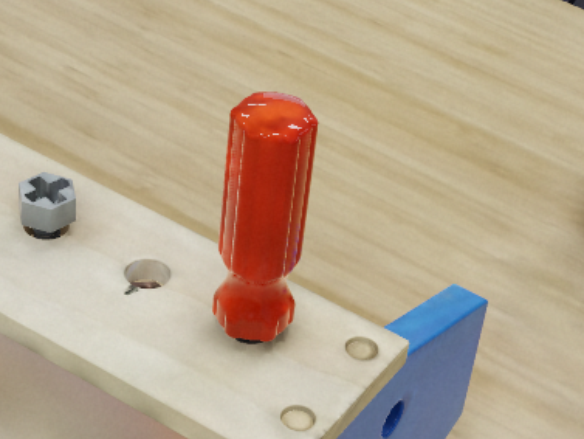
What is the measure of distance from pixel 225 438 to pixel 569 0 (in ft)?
2.946

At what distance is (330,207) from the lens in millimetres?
763

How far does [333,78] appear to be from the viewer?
84.5cm

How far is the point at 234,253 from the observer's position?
1.601ft

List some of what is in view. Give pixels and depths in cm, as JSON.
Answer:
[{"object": "grey toy bolt", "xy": [51, 194], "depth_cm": 54.7}, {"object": "red toy screwdriver", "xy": [261, 300], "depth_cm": 50.1}]

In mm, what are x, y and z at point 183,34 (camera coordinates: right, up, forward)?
(-56, 96, 863)

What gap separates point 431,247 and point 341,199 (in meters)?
0.050

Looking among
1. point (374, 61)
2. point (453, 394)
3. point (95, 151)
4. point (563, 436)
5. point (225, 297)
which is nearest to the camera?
point (225, 297)

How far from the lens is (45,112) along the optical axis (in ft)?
2.618

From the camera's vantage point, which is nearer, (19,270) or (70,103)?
(19,270)

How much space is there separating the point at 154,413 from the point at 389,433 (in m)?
0.094

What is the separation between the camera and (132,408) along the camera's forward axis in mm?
502

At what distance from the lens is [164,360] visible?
1.654ft

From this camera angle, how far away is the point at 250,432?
1.589 ft

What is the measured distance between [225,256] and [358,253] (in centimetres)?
24.9

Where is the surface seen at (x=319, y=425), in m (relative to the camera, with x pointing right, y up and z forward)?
(0.008, -0.061, 0.489)

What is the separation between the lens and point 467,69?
2.836 ft

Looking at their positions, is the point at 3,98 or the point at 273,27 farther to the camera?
the point at 273,27
